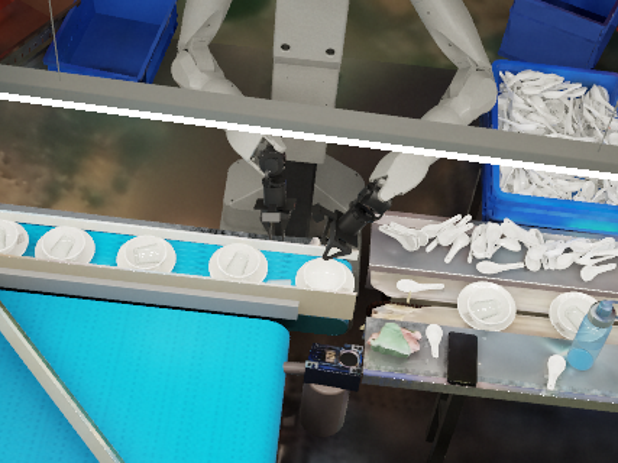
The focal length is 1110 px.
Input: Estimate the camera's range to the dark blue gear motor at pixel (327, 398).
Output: 2.84 m.
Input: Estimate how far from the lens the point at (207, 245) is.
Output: 3.03 m.
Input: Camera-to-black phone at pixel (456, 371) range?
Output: 2.81 m.
